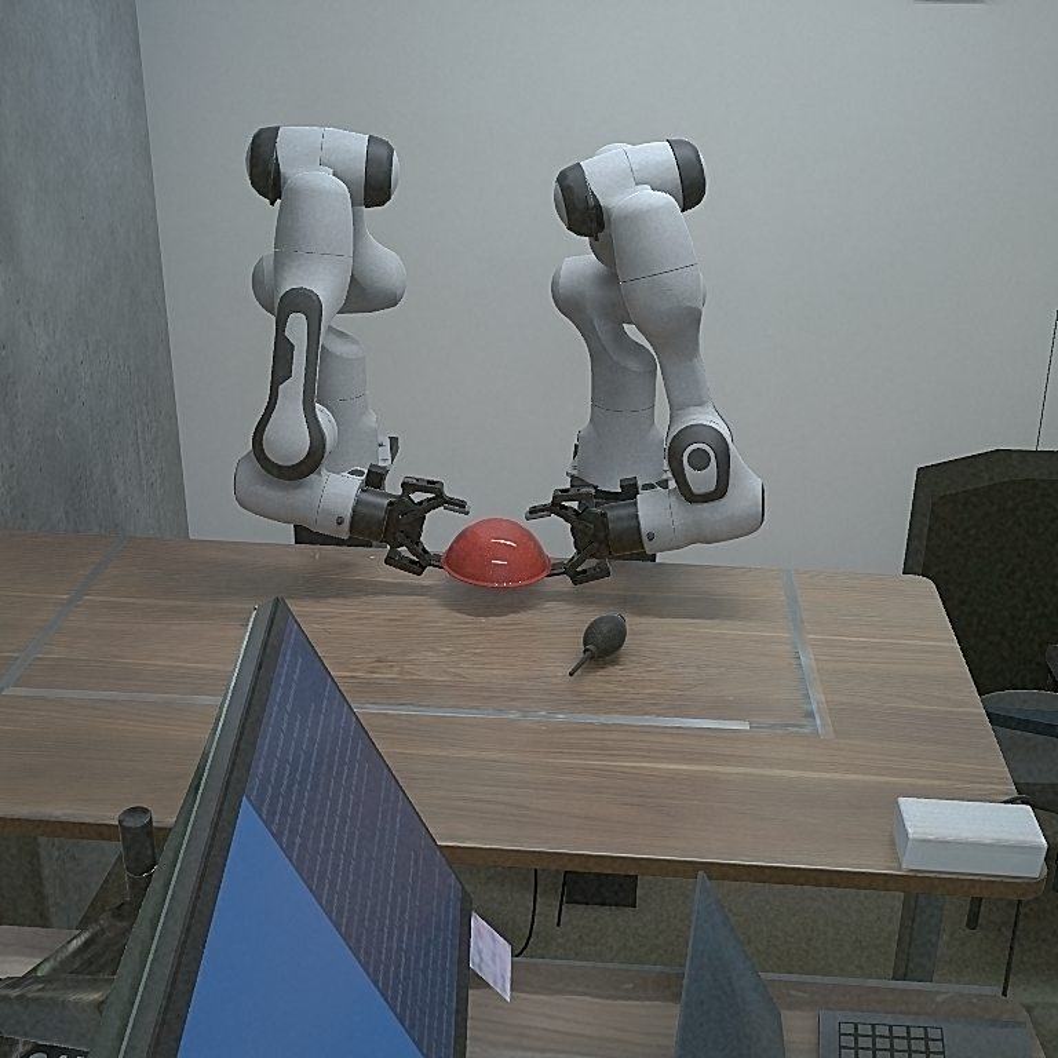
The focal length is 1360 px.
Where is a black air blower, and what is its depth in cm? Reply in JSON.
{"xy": [595, 641], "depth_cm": 179.8}
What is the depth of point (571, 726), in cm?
167.6
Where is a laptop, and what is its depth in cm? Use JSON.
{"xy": [711, 1003], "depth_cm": 124.2}
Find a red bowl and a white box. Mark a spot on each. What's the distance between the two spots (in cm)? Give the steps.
Red bowl: at (467, 555), depth ≈ 194.3 cm
White box: at (969, 842), depth ≈ 140.5 cm
Difference across the image ≈ 61.4 cm
Depth difference = 194.3 - 140.5 = 53.8 cm
Total distance = √(difference across the image² + depth difference²) = √(61.4² + 53.8²) = 81.6 cm
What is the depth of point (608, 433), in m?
2.30
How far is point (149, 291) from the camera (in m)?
2.84
